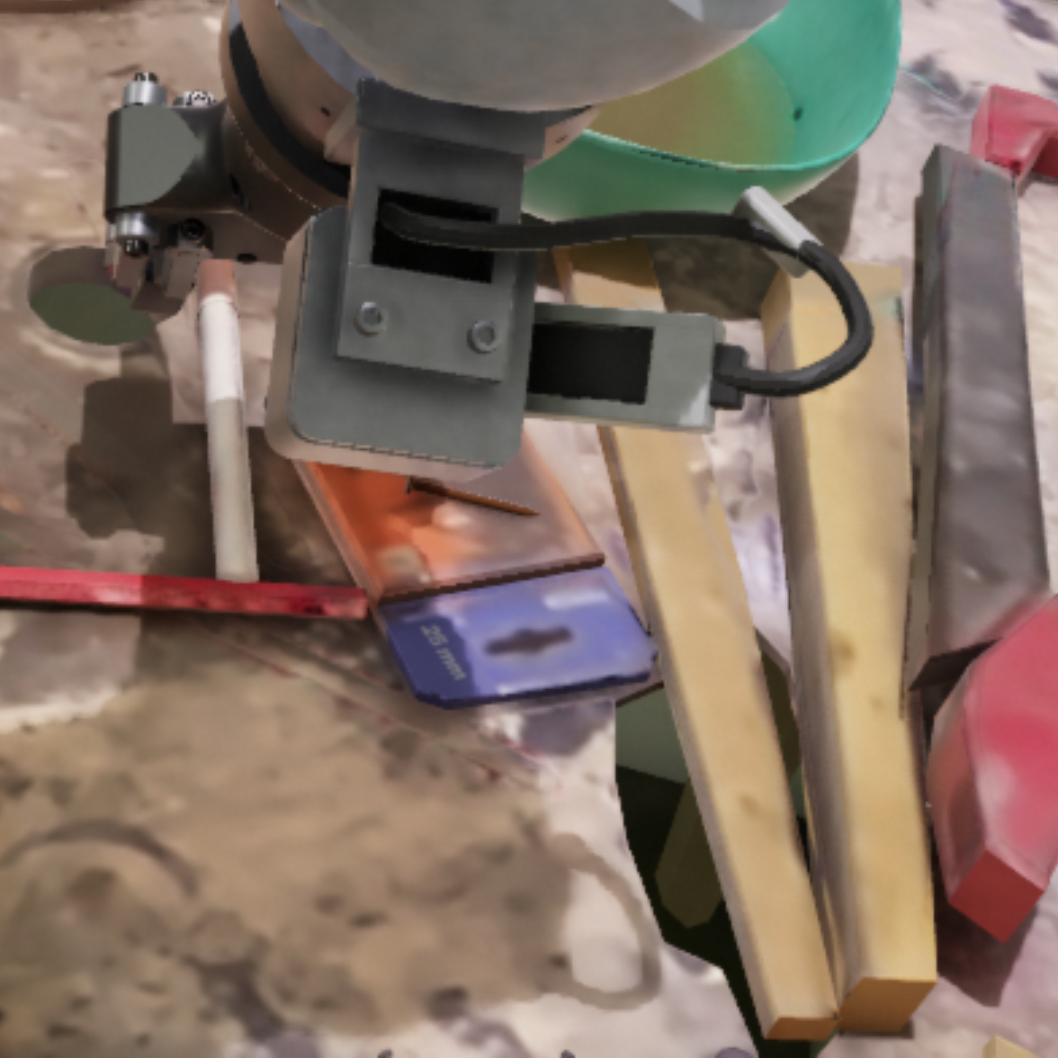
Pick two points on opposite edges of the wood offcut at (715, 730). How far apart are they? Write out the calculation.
Real span ≈ 2.4 cm
Endpoints: (680, 740), (774, 716)
Span in pixels = √((774 − 680)² + (740 − 716)²) = 97 px
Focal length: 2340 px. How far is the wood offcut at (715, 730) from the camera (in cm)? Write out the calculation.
Distance from the camera = focal length × real span ÷ span in pixels = 2340 × 2.4 ÷ 97 = 57.9 cm
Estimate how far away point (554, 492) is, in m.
0.623
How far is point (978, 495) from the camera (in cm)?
61.5
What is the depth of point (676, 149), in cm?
72.5
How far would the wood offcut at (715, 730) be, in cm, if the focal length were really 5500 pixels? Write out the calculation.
Distance from the camera = focal length × real span ÷ span in pixels = 5500 × 2.4 ÷ 97 = 136.1 cm
